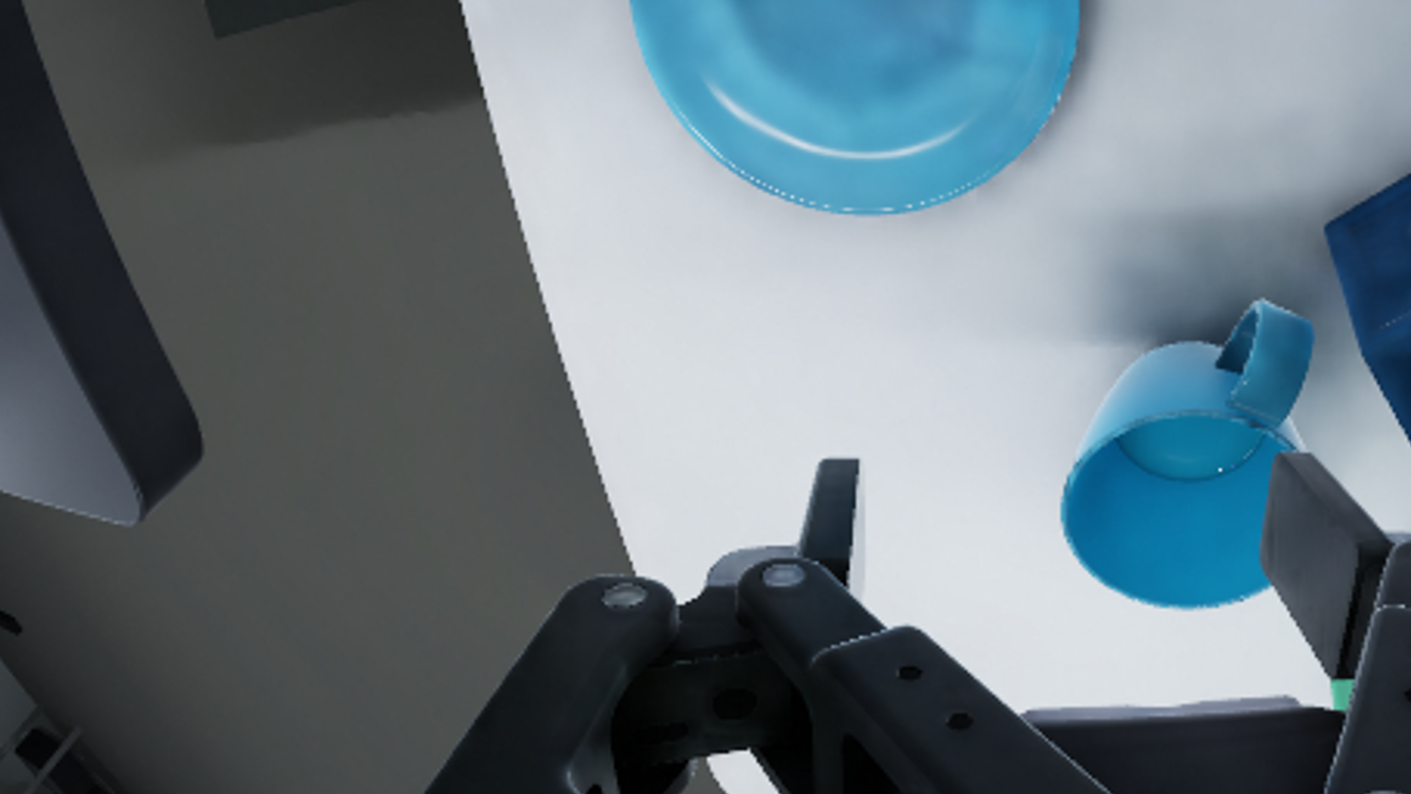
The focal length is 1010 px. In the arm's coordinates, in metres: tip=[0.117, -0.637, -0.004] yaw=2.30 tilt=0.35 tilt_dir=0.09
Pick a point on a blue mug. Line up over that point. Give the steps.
Blue mug: pixel (1136, 472)
Going straight down, the gripper lands at: (1092, 274)
Gap right in the picture ≈ 0.017 m
Gap up in the picture ≈ -0.051 m
Picture right, in the arm's axes = (cos(yaw), sin(yaw)) = (cos(2.30), sin(2.30)) = (-0.666, 0.746)
Picture up, in the arm's axes = (-sin(yaw), cos(yaw)) = (-0.746, -0.666)
Move = gap right * picture right + gap up * picture up = 0.017 * (-0.666, 0.746) + (-0.051) * (-0.746, -0.666) = (0.027, 0.047) m
Goal = tip + move = (0.117, -0.637) + (0.027, 0.047) = (0.144, -0.590) m
Distance to move = sqrt(0.027^2 + 0.047^2) = 0.054 m
Lined up already (within 0.02 m)? 0.054 >= 0.02, so no
